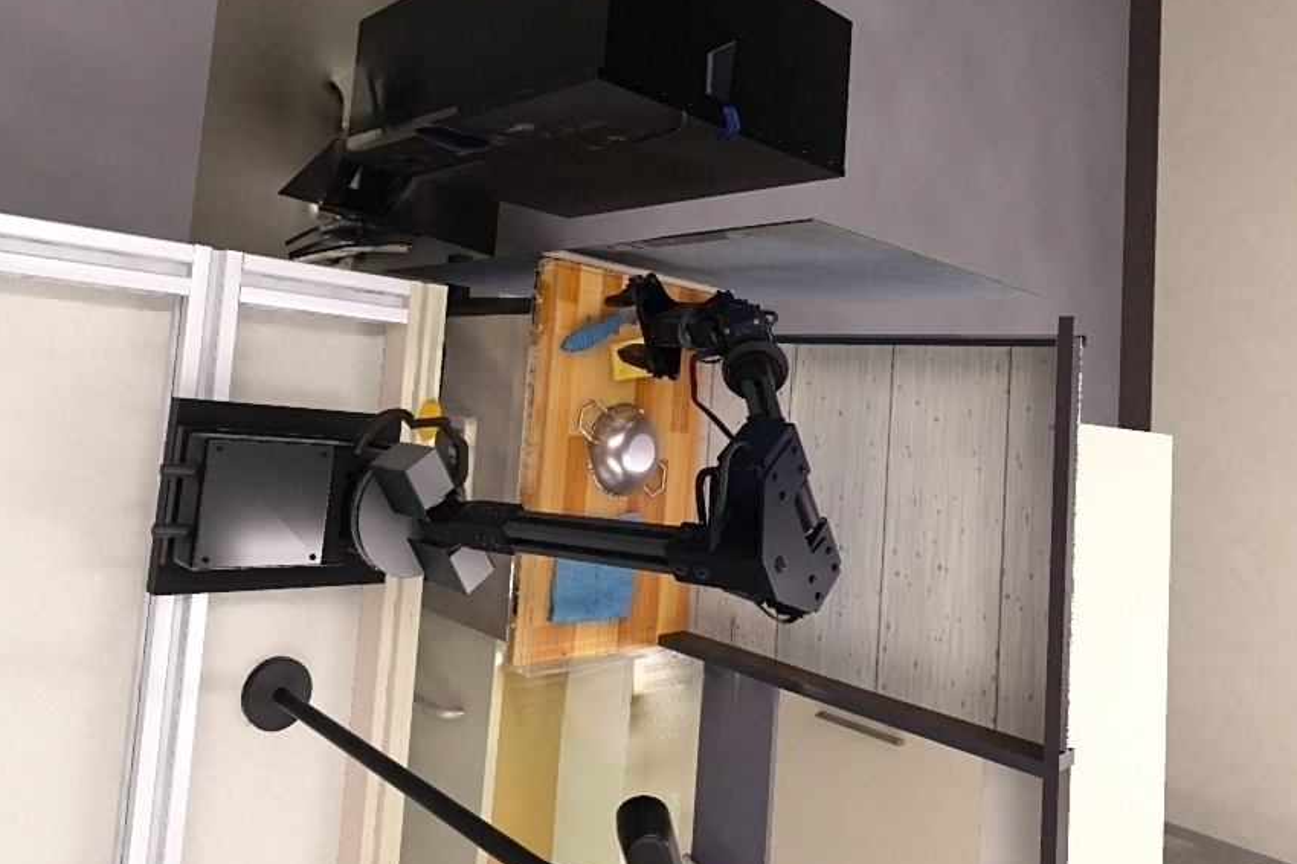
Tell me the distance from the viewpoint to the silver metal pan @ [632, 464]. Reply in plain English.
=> Somewhere near 92.7cm.
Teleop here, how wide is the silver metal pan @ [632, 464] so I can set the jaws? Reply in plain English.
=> 8.0cm or so.
